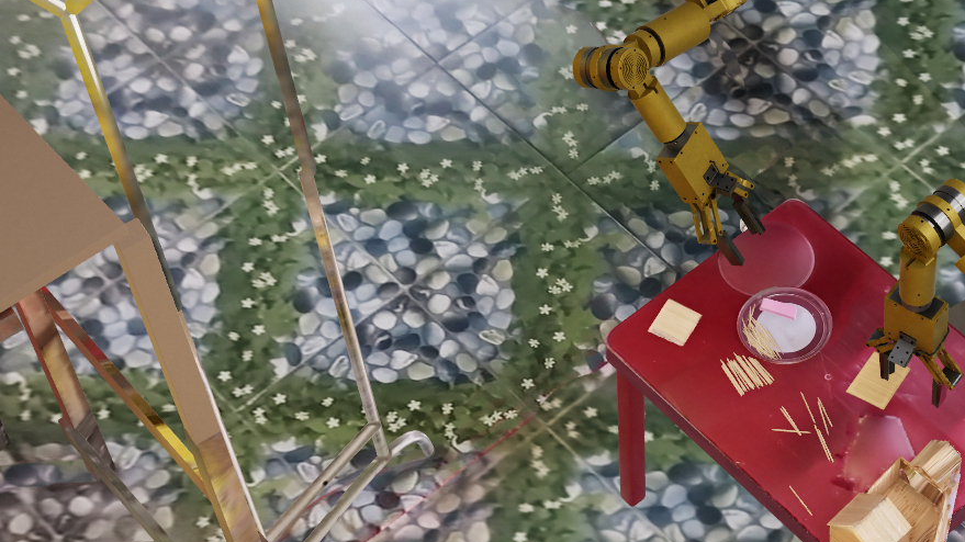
Width-wise, the clear round plastic dish @ (789, 335) comes in at 0.15 metres.
The estimated distance from the clear round plastic dish @ (789, 335) to the small square tan panel @ (673, 318) is 0.19 metres.
